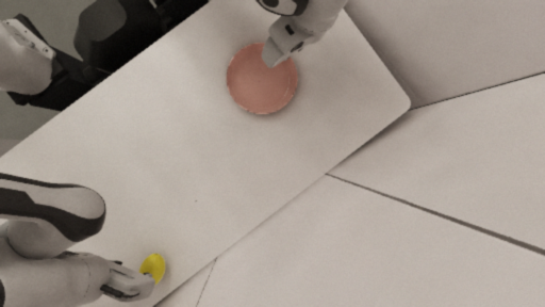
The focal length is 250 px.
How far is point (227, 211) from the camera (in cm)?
72.0
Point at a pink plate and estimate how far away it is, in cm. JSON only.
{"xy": [282, 79], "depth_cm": 71.7}
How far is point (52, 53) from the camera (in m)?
0.73
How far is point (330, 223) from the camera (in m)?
0.42
